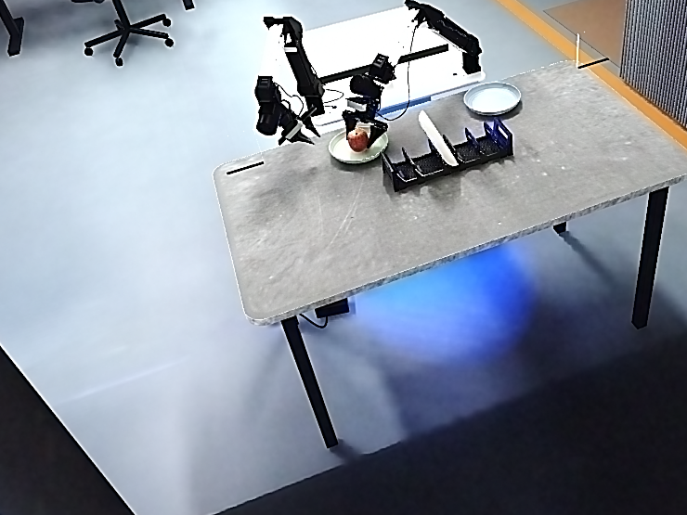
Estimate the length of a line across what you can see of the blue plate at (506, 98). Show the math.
Real size ≈ 19.2 cm
Edges: (464, 98), (519, 98)
Apparent size = 519 − 464 = 55 px
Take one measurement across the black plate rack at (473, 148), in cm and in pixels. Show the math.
Real size ≈ 41.5 cm
Edges: (383, 173), (512, 133)
Apparent size = √((512 − 383)² + (173 − 133)²) = 135 px
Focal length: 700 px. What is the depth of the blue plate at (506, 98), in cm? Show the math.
Depth = focal length × real size ÷ apparent size = 700 × 19.2 ÷ 55 = 244.4 cm
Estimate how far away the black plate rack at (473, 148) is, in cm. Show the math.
Depth = focal length × real size ÷ apparent size = 700 × 41.5 ÷ 135 = 215.2 cm
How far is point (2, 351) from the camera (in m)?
1.565
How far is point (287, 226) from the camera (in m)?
2.073
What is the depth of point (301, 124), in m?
2.117
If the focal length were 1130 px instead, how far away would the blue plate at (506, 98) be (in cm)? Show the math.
Depth = focal length × real size ÷ apparent size = 1130 × 19.2 ÷ 55 = 394.5 cm
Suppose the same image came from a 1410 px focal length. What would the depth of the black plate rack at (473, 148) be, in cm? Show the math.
Depth = focal length × real size ÷ apparent size = 1410 × 41.5 ÷ 135 = 433.4 cm
